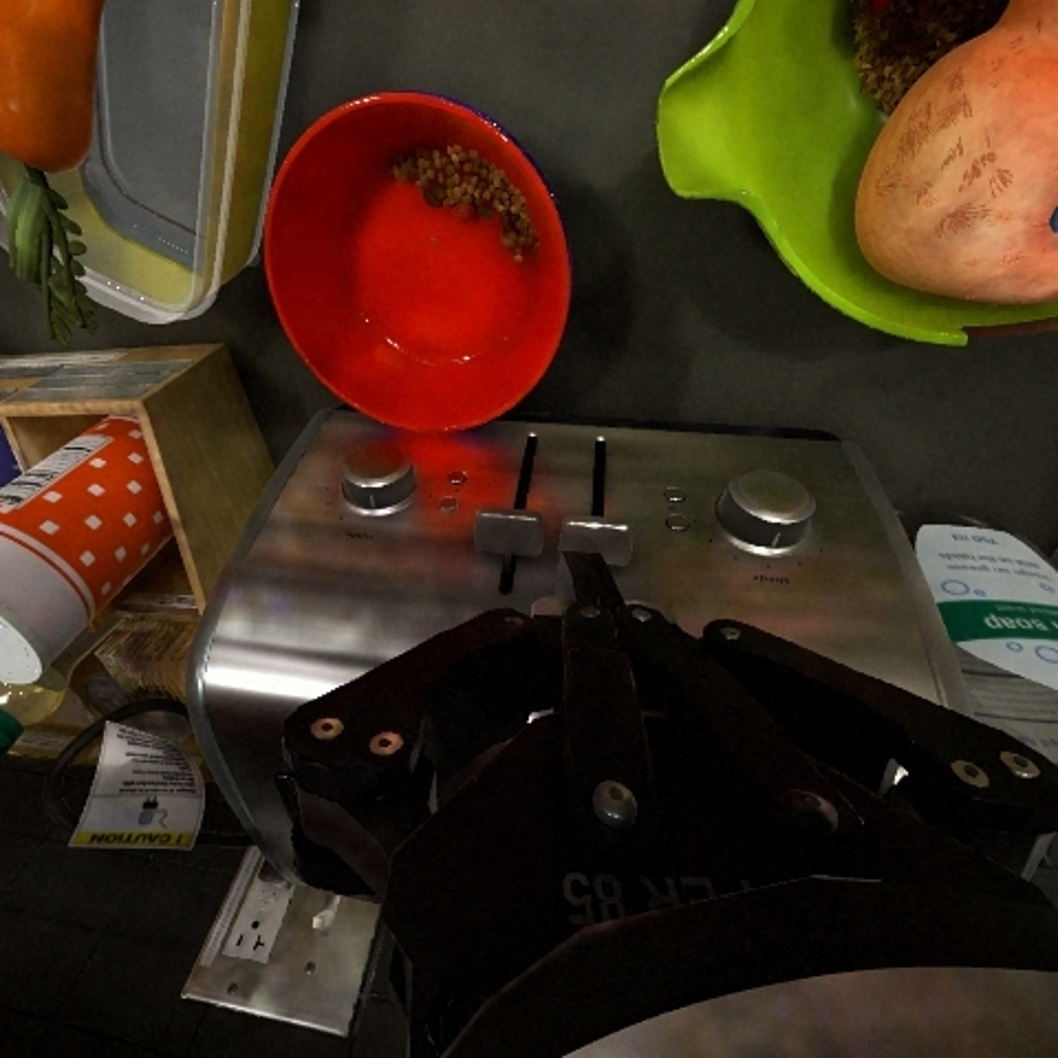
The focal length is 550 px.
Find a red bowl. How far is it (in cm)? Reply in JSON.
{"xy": [444, 340], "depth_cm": 30.3}
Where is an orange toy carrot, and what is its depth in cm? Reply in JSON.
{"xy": [54, 89], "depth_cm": 21.9}
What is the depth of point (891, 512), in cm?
23.5
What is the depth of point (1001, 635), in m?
0.241
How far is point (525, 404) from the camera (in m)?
0.330
